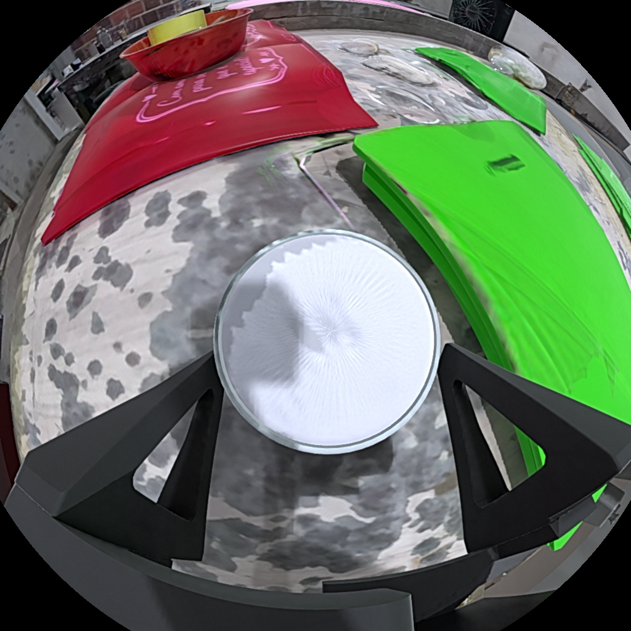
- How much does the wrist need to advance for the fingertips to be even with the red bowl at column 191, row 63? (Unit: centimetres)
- Approximately 28.4 centimetres.
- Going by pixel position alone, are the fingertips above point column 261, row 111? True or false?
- False.
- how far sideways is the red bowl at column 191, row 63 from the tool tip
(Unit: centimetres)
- I'd say 17.9 centimetres to the left.
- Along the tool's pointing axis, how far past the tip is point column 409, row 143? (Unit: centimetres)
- Roughly 13.5 centimetres ahead of the tips.
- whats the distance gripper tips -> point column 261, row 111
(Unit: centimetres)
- approx 25.4 centimetres
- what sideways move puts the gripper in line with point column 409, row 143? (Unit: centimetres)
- Close to 6.7 centimetres to the right.
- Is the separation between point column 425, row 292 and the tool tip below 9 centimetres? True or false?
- True.
